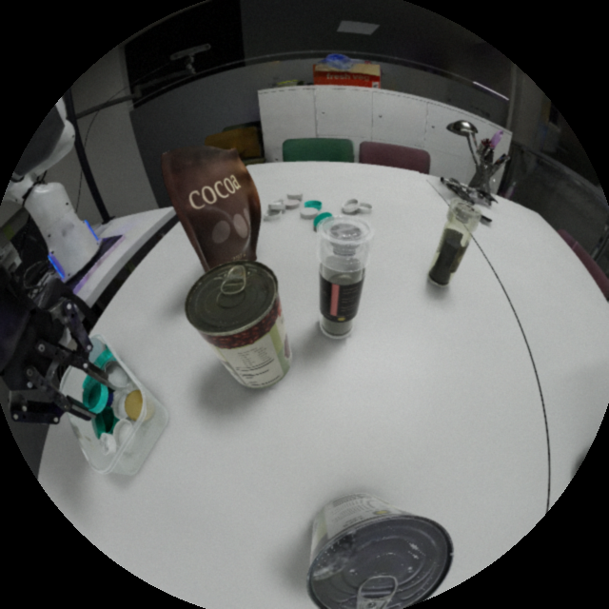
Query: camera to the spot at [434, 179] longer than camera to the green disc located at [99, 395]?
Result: Yes.
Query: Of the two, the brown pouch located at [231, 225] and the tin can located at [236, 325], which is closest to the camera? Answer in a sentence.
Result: The tin can is closest.
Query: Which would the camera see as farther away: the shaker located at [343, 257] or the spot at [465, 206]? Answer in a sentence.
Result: That would be the spot at [465, 206].
